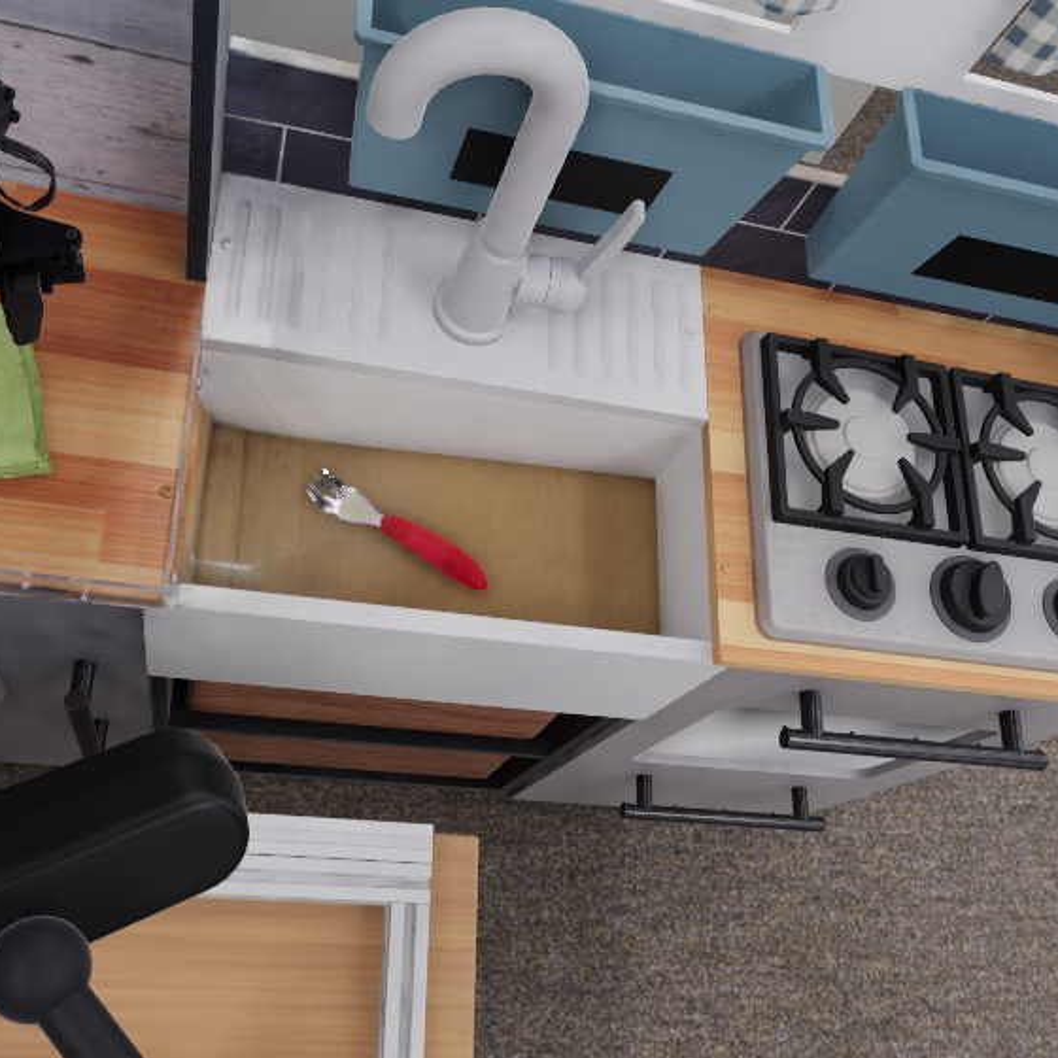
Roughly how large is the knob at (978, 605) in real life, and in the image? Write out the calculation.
Physical size ≈ 4.7 cm
Endpoints: (961, 561), (989, 631)
Apparent size = √((989 − 961)² + (631 − 561)²) = 75 px
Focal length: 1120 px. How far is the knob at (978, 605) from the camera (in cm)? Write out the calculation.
Distance = focal length × physical size / apparent size = 1120 × 4.7 / 75 = 70.2 cm
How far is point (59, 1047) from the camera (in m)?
0.19
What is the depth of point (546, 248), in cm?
73.9
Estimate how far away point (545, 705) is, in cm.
78.3
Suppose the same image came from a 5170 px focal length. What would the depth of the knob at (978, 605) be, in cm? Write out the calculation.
Distance = focal length × physical size / apparent size = 5170 × 4.7 / 75 = 324.0 cm
